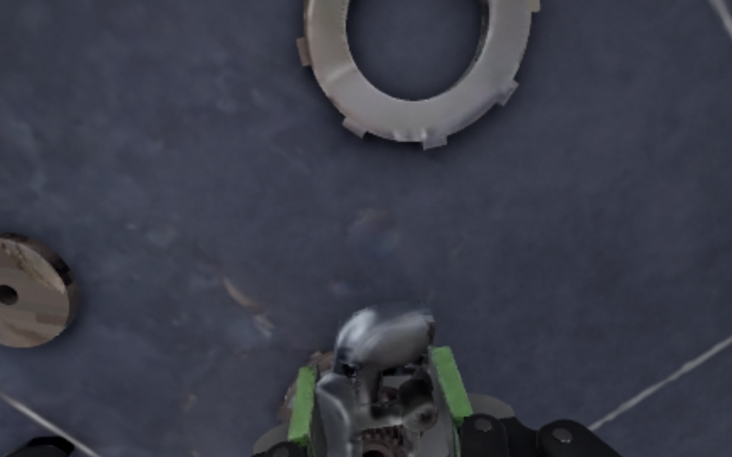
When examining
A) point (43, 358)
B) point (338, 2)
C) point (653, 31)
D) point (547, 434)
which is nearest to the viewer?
point (547, 434)

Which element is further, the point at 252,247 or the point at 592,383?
the point at 592,383

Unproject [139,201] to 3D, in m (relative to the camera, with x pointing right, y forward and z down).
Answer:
(-0.117, 0.210, -0.013)

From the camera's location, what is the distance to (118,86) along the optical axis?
19.4 centimetres

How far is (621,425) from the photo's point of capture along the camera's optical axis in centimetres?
26.5

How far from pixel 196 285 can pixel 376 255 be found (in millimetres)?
101

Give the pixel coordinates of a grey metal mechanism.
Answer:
(358, 412)

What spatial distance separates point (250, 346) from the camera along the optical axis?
0.237m

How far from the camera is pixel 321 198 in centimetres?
21.4

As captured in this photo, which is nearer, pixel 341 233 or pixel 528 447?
pixel 528 447

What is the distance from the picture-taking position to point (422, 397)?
13.2 cm

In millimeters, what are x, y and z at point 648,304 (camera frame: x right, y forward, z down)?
(162, 240, 45)

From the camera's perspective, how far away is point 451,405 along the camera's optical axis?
0.122 metres

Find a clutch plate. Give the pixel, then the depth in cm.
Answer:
[432, 125], 19.5 cm

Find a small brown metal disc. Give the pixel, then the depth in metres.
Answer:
[37, 289], 0.211 metres

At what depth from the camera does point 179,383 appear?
0.242 meters

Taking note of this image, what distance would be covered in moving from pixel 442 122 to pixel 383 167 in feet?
0.119

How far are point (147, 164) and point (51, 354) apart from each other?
0.435ft

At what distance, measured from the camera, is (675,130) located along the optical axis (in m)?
0.213

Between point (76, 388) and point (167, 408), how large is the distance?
5.5 cm
